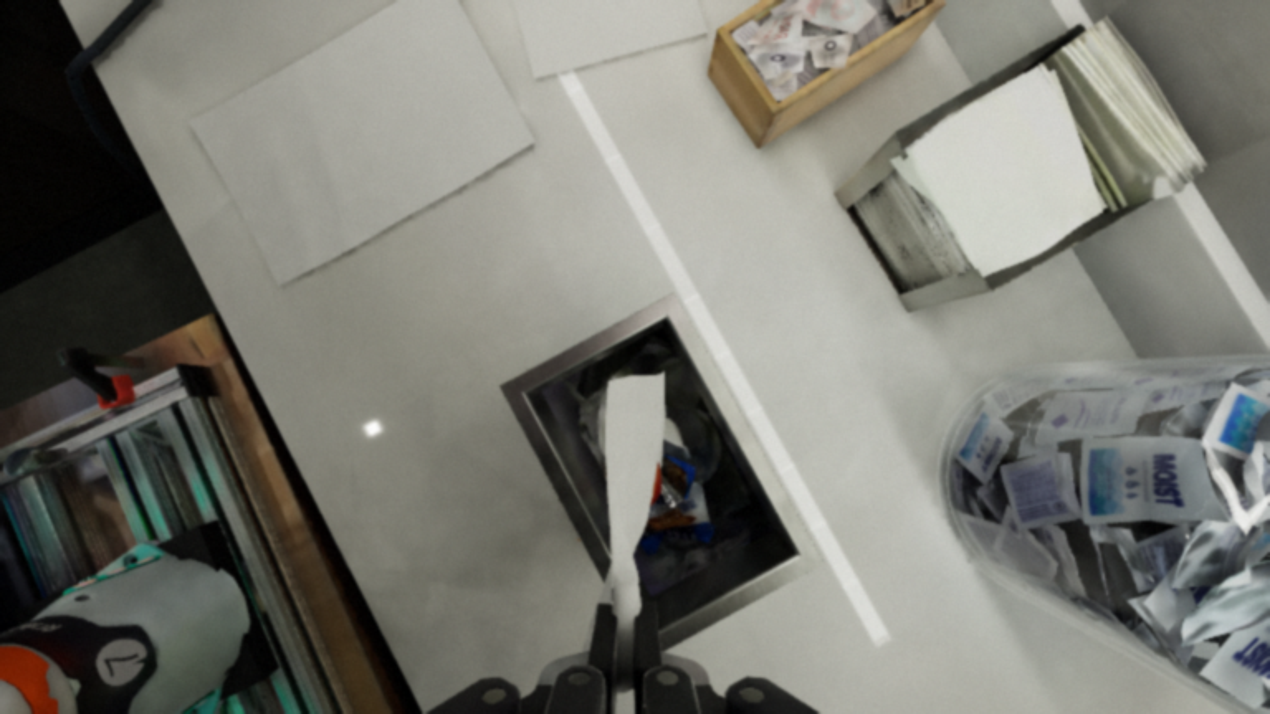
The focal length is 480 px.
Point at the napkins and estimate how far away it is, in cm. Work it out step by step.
Pixel: (1153, 151)
Edges: (1064, 45), (1159, 198)
Apparent span = sqrt((1159 - 1064)^2 + (198 - 45)^2) = 180 px
Physical span: about 13.0 cm
Depth = focal length * physical span / apparent span = 480 * 13.0 / 180 = 34.7 cm
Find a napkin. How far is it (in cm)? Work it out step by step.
Pixel: (973, 174)
Edges: (966, 107), (1057, 242)
Apparent span = sqrt((1057 - 966)^2 + (242 - 107)^2) = 163 px
Physical span: about 12.0 cm
Depth = focal length * physical span / apparent span = 480 * 12.0 / 163 = 35.3 cm
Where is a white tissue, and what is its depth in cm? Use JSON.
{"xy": [647, 418], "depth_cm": 26.2}
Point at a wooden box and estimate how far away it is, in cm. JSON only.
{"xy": [792, 93], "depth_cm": 41.7}
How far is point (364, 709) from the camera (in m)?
0.54
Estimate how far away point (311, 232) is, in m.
0.47
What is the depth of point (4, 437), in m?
0.56
